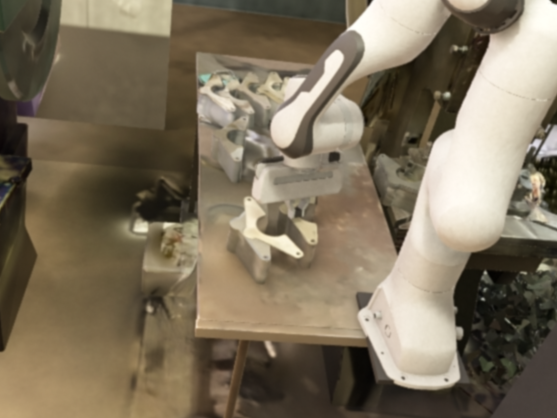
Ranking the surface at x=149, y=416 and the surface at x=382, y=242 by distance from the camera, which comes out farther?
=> The surface at x=149, y=416
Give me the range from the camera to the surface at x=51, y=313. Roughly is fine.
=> 202 cm
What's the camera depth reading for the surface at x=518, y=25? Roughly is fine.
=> 76 cm
